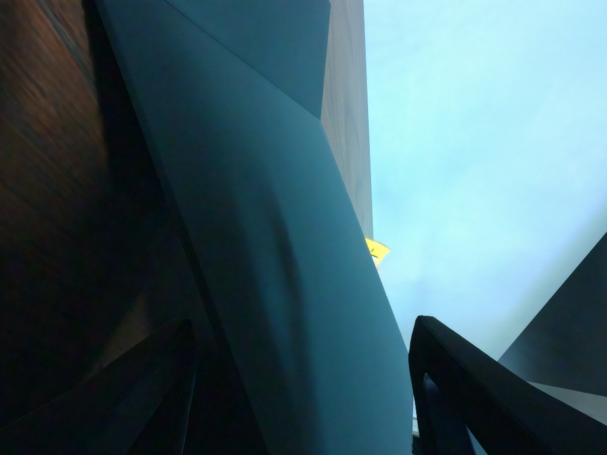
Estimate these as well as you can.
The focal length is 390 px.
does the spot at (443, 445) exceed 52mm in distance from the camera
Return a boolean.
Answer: True
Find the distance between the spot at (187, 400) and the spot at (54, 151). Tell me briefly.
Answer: Roughly 61mm.
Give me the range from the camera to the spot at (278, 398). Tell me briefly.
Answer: 86mm from the camera.
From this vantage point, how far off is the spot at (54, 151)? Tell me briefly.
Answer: It's roughly 82mm from the lens.
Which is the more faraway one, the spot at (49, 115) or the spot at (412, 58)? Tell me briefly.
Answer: Probably the spot at (412, 58).
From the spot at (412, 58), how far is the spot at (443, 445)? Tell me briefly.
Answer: I get 498mm.
